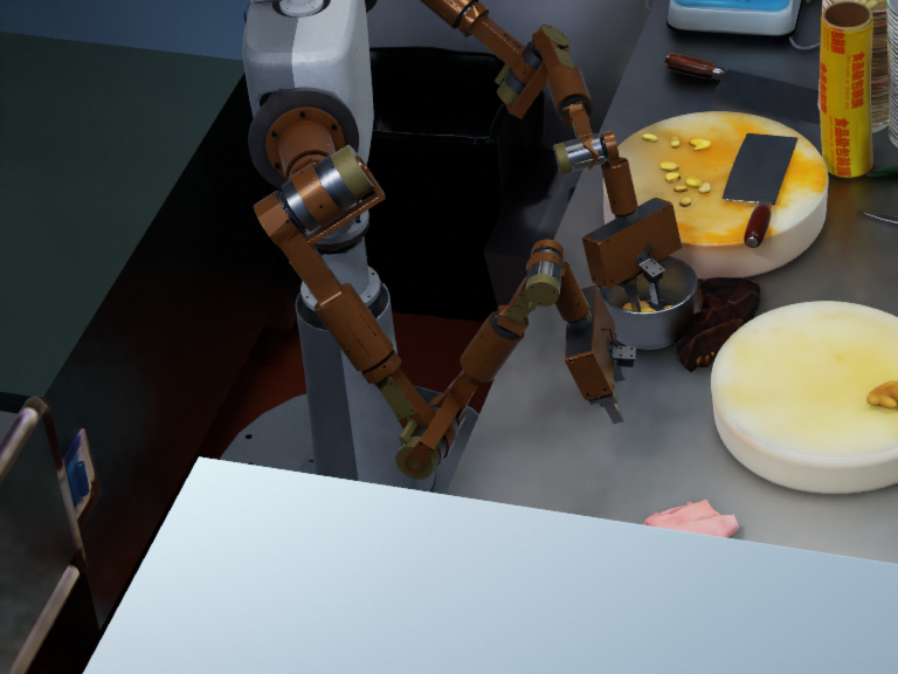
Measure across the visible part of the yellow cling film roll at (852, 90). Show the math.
Actual size: about 8.5 cm
Edge pixels: (819, 90), (871, 90)
Size in pixels = 871 - 819 = 52 px
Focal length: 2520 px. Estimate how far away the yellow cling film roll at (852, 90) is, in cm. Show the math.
Depth = focal length * actual size / size in pixels = 2520 * 8.5 / 52 = 411.9 cm
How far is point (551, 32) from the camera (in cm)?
420.7
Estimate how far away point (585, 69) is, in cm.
523.2
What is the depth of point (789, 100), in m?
4.537
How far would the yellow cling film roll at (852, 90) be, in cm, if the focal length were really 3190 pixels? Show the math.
Depth = focal length * actual size / size in pixels = 3190 * 8.5 / 52 = 521.4 cm
